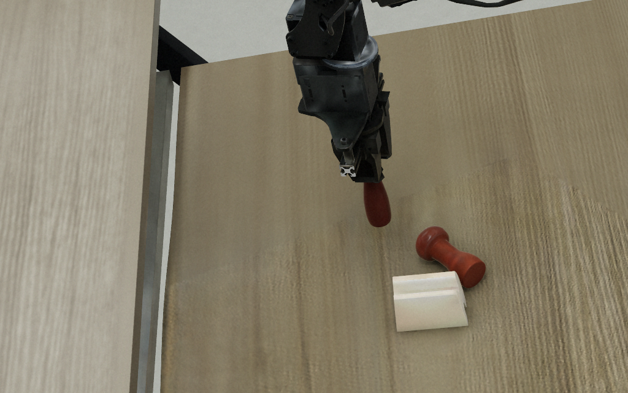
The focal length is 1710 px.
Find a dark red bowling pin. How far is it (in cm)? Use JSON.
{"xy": [377, 192], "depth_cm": 123.5}
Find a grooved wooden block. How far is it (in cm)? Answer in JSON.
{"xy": [441, 309], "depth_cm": 122.7}
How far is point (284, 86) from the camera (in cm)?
148.4
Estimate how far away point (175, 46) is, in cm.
152.3
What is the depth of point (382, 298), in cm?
127.5
